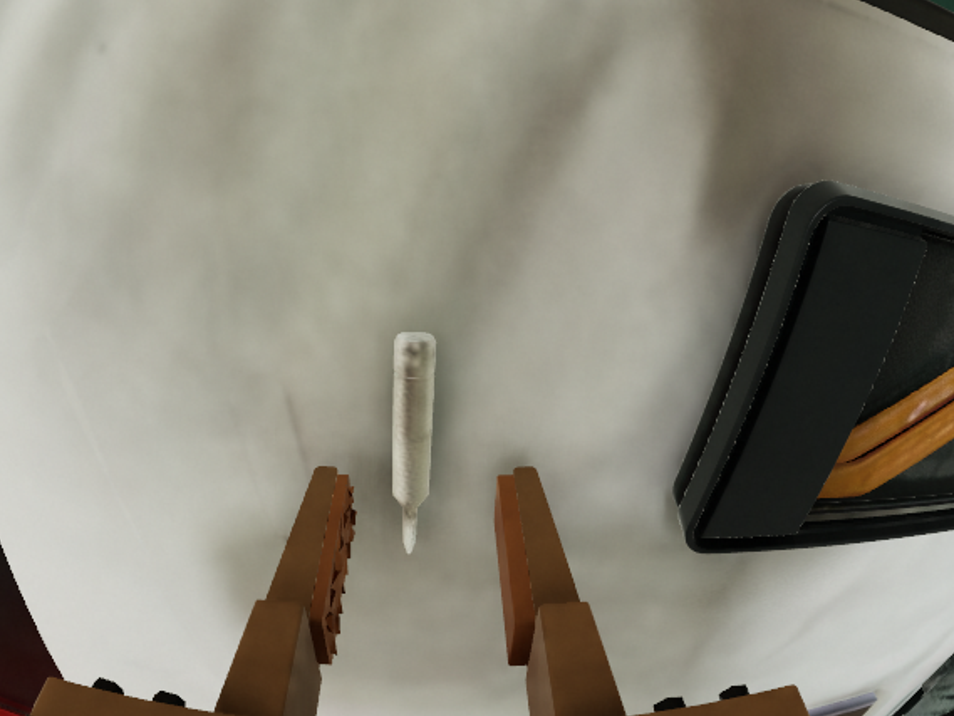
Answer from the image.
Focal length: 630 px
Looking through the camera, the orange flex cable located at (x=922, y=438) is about 12.1 centimeters away.
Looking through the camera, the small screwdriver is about 12.3 centimeters away.
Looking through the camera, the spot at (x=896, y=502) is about 13.3 centimeters away.
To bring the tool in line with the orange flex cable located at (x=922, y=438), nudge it right.
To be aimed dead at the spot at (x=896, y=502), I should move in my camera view down.
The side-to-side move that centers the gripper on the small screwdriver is 0.3 centimeters left.
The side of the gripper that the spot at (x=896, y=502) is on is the right.
